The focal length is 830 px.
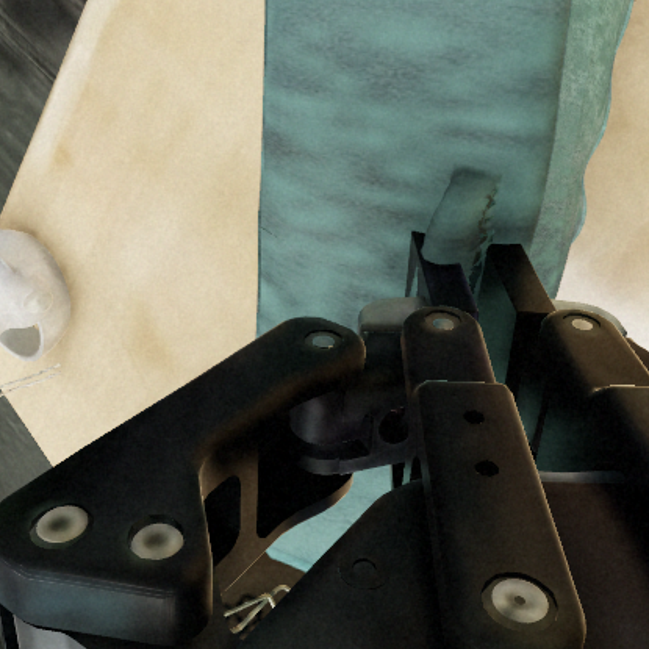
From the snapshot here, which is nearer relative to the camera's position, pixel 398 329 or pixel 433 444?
pixel 433 444

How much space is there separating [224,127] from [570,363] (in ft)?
1.122

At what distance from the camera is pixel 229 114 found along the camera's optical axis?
42.4 centimetres

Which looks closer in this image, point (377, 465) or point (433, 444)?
point (433, 444)

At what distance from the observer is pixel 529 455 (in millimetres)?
91

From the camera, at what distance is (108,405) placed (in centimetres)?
60.8

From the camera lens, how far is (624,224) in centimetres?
31.4

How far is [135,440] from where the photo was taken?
0.096 m

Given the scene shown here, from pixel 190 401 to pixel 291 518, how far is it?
0.028 meters

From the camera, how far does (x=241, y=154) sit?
428 mm

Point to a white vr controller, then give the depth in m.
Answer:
(7, 263), 0.550 m

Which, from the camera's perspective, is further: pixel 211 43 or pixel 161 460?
pixel 211 43

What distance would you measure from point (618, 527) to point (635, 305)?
250mm

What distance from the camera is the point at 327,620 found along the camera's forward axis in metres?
0.077

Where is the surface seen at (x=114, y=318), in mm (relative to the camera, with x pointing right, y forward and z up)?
(-142, 560, 4)

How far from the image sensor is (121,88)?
1.542 feet

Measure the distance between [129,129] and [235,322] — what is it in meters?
0.128

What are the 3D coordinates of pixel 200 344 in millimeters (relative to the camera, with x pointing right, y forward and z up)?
(-76, 510, -12)
